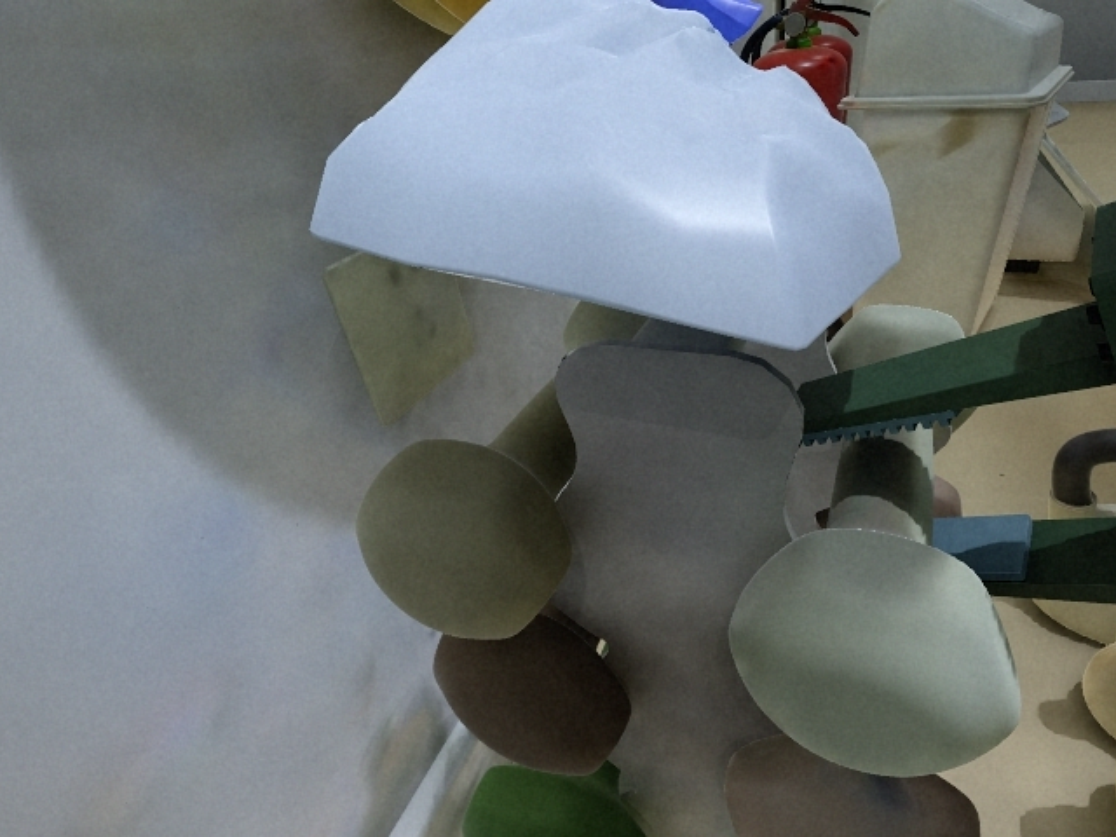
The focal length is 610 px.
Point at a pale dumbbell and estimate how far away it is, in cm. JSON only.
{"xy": [862, 673], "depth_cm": 11.3}
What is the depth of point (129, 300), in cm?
20.3
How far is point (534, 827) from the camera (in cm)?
23.1
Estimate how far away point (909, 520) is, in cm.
15.1
